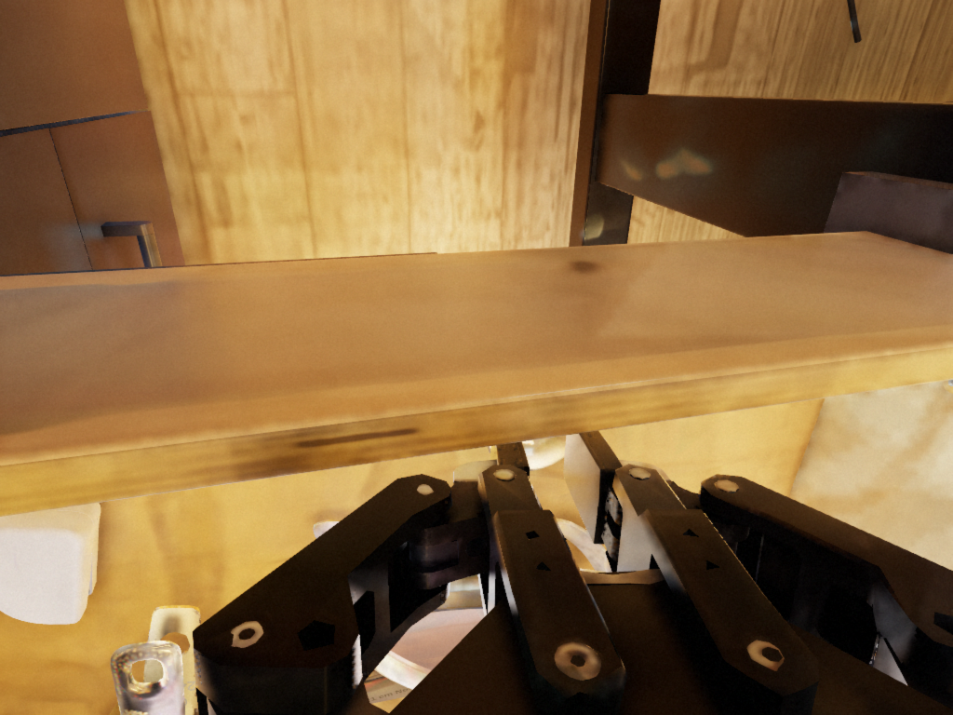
Left or right of the claw is the point at [906, 200]? Tell me briefly. Answer: The point at [906, 200]? right.
For the point at [895, 136], what's the left/right correction for the gripper? No need to be exact. Tell me briefly. Answer: Roughly 21 cm right for the point at [895, 136].
How far forward until the jaws are level with the point at [906, 200]? No need to be exact. Tell me briefly. Answer: Around 7 cm to go.
What is the Euclidean distance from the gripper fingertips to the point at [28, 648]? No need to be exact. Tell me briefly. Answer: About 22 cm from the point at [28, 648].
In the wrist camera's image, what's the vertical gap between the point at [906, 200] and the gripper's pointing direction? No need to be exact. Tell me briefly. Answer: 8 cm up relative to the gripper axis.
